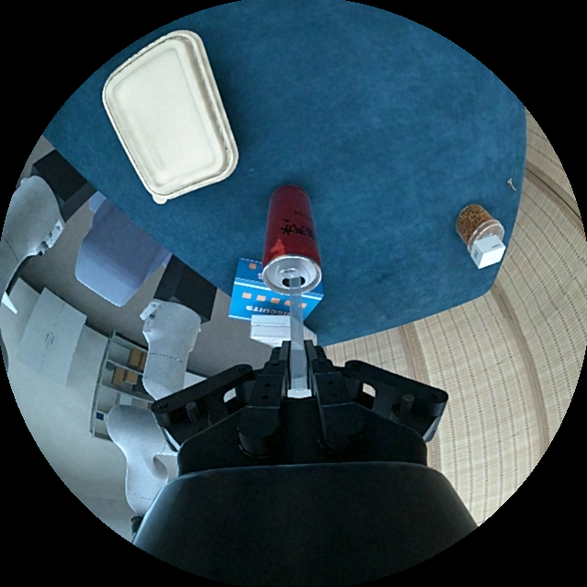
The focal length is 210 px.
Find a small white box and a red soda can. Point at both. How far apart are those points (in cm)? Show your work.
Small white box: at (492, 255), depth ≈ 22.0 cm
Red soda can: at (286, 208), depth ≈ 20.7 cm
Offset across the image ≈ 33.4 cm
Depth offset = 22.0 - 20.7 = 1.3 cm
Straight-line distance = √(offset across the image² + depth offset²) = √(33.4² + 1.3²) = 33.4 cm
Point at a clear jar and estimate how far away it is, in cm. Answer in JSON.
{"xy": [480, 215], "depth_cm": 22.8}
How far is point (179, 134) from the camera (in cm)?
14.3
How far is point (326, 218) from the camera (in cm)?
30.0
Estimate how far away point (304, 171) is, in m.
0.237
